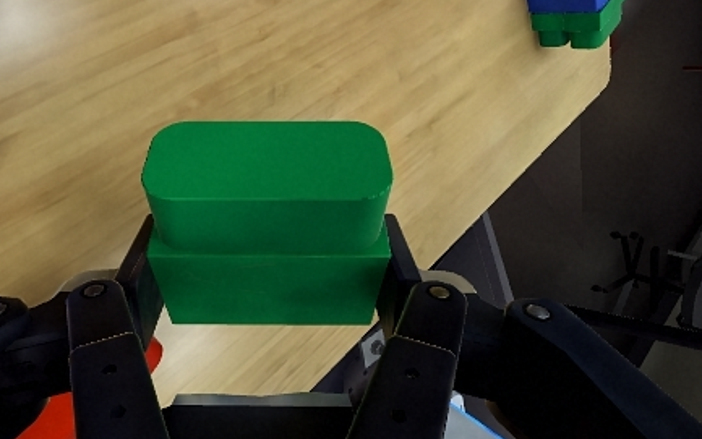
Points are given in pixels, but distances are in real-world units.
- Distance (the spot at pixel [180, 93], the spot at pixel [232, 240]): 167 mm.
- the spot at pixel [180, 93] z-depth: 244 mm.
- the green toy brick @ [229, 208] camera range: 102 mm.
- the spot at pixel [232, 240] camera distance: 112 mm.
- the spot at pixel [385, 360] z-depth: 80 mm.
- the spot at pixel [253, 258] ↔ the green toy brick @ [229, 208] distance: 19 mm.
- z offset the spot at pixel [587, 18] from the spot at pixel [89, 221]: 229 mm.
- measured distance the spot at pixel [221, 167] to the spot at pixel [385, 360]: 57 mm.
